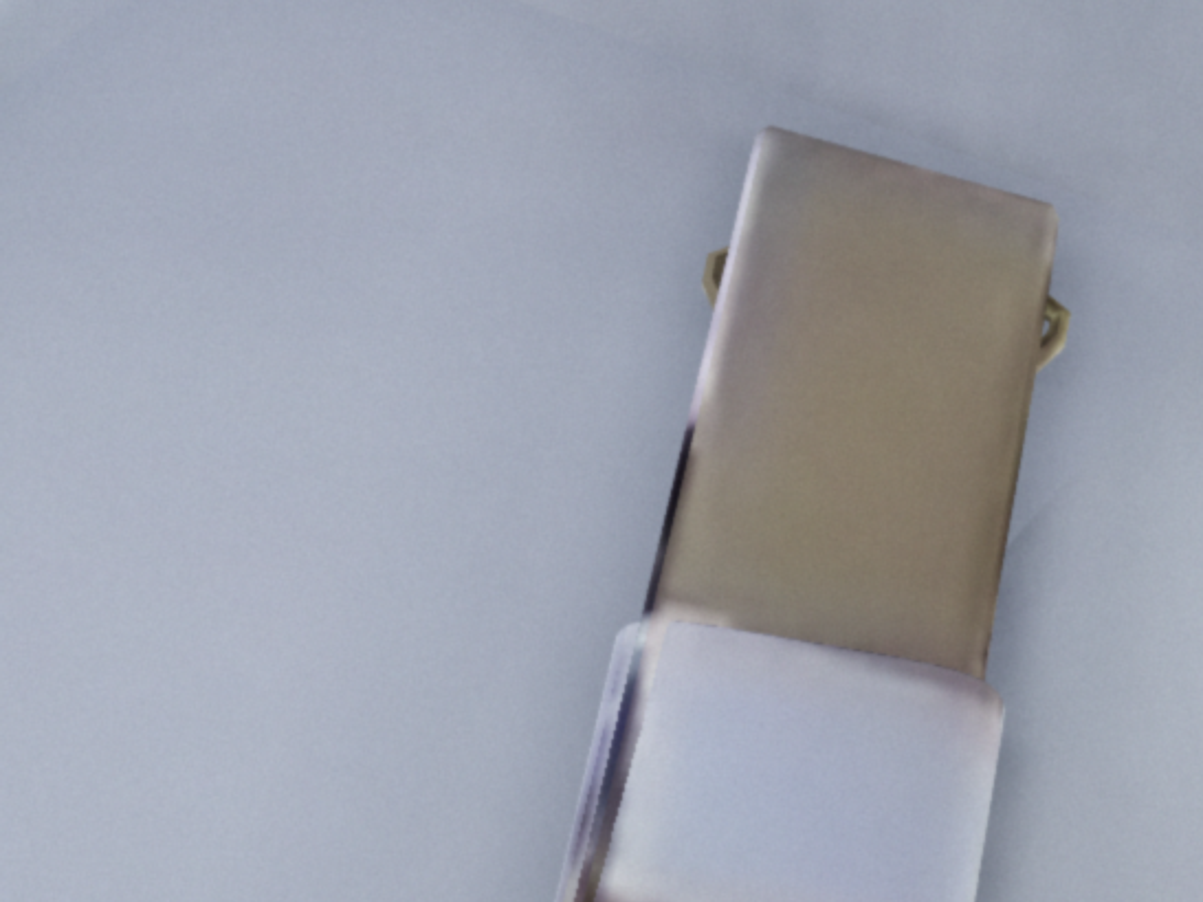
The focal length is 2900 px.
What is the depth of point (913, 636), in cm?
37.6
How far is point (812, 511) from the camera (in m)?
0.382
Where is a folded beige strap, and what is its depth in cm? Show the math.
Position in the image: (845, 324)
Endpoints: (647, 593), (989, 649)
Span in the image = √((989 - 647)² + (649 - 593)²) = 347 px
Physical span ≈ 4.5 cm
Distance = focal length × physical span / span in the image = 2900 × 4.5 / 347 = 37.6 cm
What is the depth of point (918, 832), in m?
0.360
